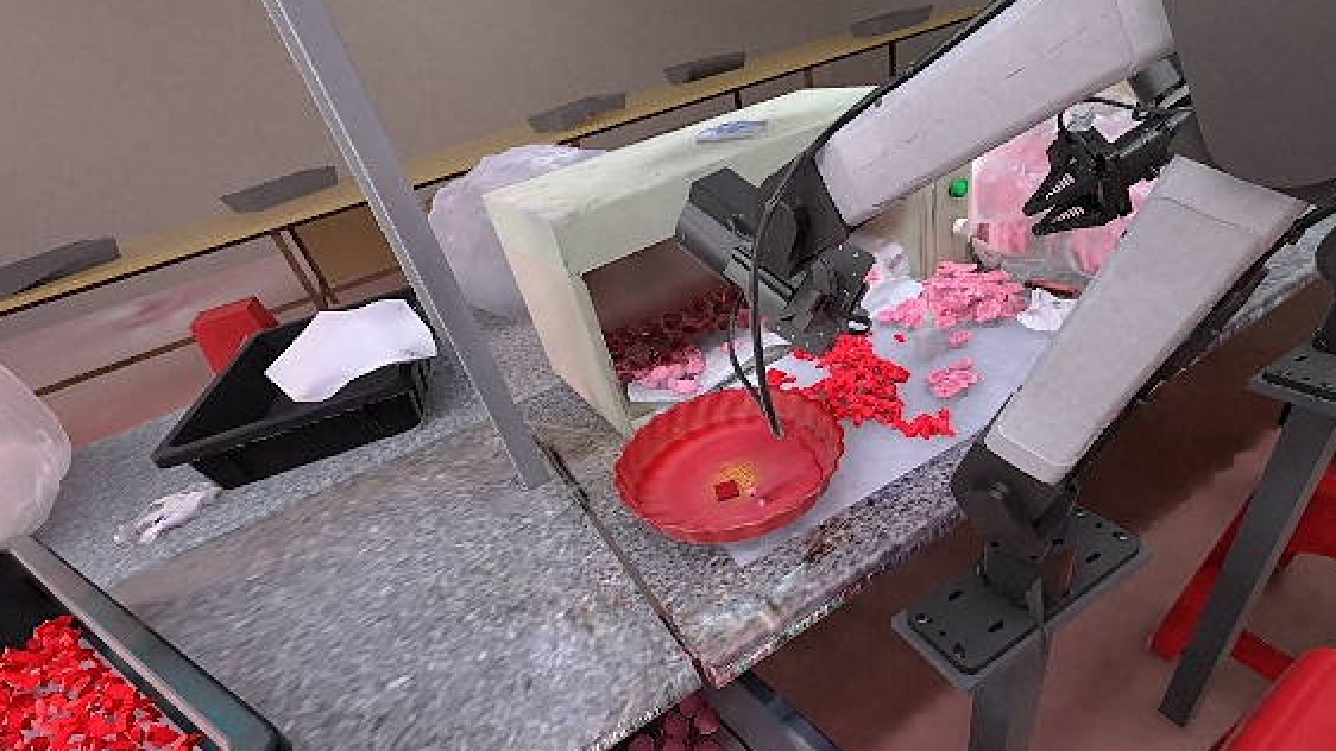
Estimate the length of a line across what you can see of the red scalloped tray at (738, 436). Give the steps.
True span ≈ 24.8 cm
Opposite edges: (613, 465), (838, 465)
Span in pixels = 838 − 613 = 225 px
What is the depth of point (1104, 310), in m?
0.32
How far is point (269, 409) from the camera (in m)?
1.10
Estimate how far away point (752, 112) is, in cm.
94.6
